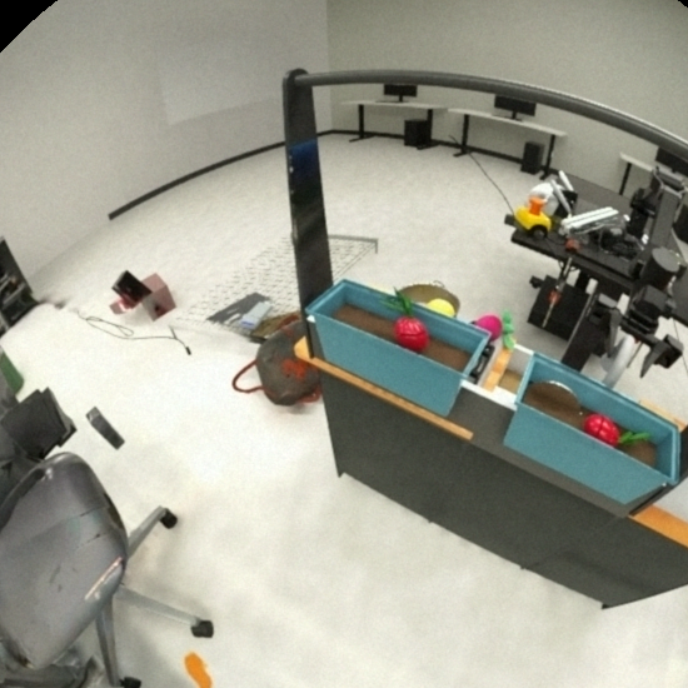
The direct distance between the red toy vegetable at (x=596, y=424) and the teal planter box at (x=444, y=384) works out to 22 cm.
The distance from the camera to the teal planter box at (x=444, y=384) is 46 cm.
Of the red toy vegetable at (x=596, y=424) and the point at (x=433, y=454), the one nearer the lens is the red toy vegetable at (x=596, y=424).
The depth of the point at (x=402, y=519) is 96 cm.
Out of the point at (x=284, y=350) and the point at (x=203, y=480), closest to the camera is the point at (x=203, y=480).
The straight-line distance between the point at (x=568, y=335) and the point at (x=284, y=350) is 130 cm.
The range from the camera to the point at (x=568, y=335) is 141 cm.
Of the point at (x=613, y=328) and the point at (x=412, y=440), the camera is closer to the point at (x=613, y=328).
